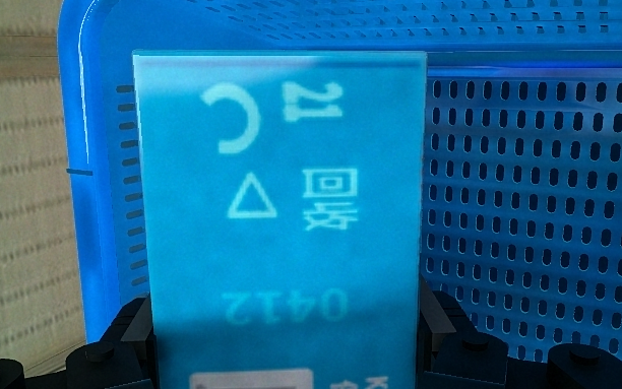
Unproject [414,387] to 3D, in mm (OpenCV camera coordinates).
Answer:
(22, 40, 125)

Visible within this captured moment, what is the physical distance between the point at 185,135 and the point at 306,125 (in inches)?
0.88

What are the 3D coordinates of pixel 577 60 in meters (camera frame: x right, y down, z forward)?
(0.108, -0.054, 0.241)

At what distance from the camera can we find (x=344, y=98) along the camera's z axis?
10.9 centimetres

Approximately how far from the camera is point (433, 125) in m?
0.274

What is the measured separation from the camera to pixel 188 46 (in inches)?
10.47

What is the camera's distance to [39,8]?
899 millimetres

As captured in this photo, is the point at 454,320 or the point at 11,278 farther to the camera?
the point at 11,278

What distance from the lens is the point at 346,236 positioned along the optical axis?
0.115m

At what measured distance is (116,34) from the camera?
9.37 inches

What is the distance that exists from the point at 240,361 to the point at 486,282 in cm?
18.4

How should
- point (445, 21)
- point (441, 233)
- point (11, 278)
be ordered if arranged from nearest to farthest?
point (445, 21), point (441, 233), point (11, 278)

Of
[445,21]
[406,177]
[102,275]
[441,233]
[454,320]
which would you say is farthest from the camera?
[441,233]

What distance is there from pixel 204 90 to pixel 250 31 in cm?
17.2

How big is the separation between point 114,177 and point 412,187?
168 millimetres

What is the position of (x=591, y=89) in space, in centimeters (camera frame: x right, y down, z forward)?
(11.3, -4.2, 24.1)

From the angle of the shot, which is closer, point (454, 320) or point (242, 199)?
point (242, 199)

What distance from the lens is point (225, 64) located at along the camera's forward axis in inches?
4.25

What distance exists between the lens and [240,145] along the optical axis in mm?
111

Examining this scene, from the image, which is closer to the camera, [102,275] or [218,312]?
[218,312]

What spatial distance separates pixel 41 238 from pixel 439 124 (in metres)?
0.841

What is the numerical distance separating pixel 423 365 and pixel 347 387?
1.6cm

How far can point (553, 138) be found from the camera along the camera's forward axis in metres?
0.251
